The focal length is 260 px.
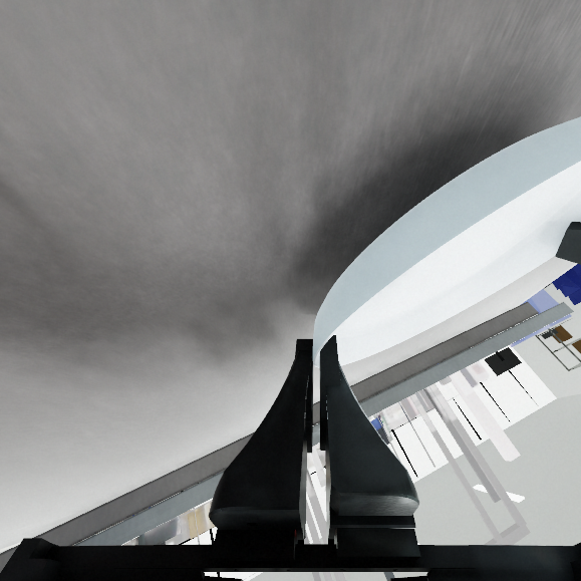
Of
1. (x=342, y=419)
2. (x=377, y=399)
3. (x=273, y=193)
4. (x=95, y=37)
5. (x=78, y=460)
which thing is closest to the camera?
(x=95, y=37)

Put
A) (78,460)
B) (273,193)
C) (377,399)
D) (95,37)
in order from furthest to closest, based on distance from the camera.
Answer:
(377,399), (78,460), (273,193), (95,37)

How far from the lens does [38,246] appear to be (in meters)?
0.10

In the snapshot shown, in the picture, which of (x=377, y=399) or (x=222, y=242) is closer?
(x=222, y=242)

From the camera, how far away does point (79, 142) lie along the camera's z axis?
7.6cm

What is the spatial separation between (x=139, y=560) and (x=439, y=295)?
232 millimetres

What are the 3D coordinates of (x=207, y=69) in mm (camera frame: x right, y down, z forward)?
(-21, -59, 71)

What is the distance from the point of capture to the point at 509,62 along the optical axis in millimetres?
93

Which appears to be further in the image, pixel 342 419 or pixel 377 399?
pixel 377 399

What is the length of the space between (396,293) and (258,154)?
115mm

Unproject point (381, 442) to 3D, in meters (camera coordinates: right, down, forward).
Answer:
(0.030, 0.048, 0.078)

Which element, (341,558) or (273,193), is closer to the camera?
(341,558)

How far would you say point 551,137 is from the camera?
0.06 meters

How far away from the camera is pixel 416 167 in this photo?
0.400 ft

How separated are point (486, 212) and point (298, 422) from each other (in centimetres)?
8.5

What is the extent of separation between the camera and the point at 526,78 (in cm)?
10.1

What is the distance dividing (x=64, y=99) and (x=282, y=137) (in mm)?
57

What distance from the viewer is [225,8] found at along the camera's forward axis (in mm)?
63

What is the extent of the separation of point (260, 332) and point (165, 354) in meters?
0.07

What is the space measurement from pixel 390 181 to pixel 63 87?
0.391 feet

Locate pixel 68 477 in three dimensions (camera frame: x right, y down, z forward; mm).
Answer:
(-248, 215, 331)

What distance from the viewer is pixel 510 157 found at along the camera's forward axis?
65 mm

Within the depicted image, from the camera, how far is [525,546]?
0.07 m
